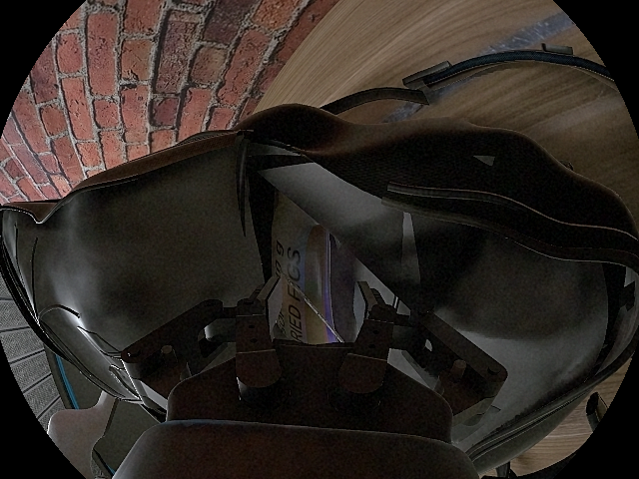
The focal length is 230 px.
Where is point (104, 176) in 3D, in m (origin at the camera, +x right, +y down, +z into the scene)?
(-0.107, -0.032, 0.076)

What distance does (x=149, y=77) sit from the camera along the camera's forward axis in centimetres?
26.2

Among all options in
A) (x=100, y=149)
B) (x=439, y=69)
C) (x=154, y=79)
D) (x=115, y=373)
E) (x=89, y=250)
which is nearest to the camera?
(x=89, y=250)

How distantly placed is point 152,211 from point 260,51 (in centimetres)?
39.5

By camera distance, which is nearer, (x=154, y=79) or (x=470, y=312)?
(x=470, y=312)

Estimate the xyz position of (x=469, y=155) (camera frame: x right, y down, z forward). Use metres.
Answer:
(0.064, -0.036, 0.079)

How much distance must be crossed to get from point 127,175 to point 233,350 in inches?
5.55

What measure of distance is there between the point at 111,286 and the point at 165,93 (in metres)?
0.439

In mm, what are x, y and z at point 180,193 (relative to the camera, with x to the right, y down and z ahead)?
(-79, -26, 113)

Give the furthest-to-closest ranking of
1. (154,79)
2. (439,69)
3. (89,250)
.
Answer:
(154,79) → (439,69) → (89,250)

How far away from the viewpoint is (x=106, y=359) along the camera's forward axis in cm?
9.6

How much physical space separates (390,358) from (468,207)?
0.424 ft

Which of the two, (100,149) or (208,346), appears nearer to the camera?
(208,346)

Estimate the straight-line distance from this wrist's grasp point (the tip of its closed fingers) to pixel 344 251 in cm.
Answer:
9.3

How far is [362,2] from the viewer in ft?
0.654

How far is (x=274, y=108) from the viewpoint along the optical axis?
15.7cm

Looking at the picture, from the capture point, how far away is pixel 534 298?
73 mm

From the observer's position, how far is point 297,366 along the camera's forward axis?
0.066 m

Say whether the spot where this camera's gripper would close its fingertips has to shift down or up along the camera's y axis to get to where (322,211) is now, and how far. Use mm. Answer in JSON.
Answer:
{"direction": "up", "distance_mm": 54}

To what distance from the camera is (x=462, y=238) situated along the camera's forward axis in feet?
0.308

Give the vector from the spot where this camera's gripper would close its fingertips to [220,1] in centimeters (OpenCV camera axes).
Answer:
(-14.7, -39.2, 4.0)

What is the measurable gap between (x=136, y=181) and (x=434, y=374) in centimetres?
17.3

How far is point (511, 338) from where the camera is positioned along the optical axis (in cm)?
7.9

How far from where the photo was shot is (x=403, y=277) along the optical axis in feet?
0.400

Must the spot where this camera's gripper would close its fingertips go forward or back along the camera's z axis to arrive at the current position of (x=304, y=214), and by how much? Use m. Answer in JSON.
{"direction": "forward", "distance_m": 0.075}

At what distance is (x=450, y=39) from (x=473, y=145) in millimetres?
179

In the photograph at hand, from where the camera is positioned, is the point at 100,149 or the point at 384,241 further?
the point at 100,149
